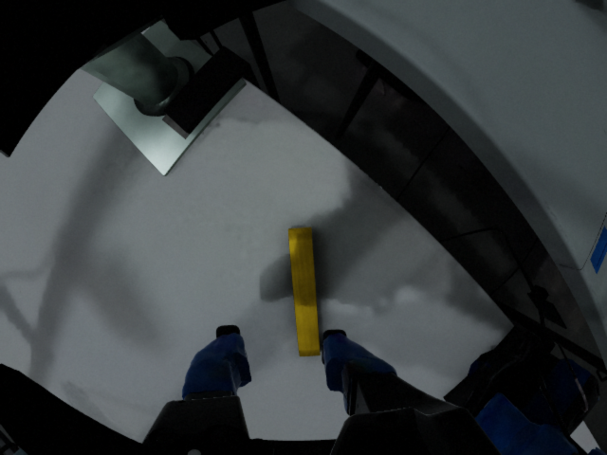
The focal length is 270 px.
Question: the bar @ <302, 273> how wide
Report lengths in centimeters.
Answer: Probably around 1.3 centimeters.

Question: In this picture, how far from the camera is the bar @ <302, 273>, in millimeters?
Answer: It's about 150 millimeters away.

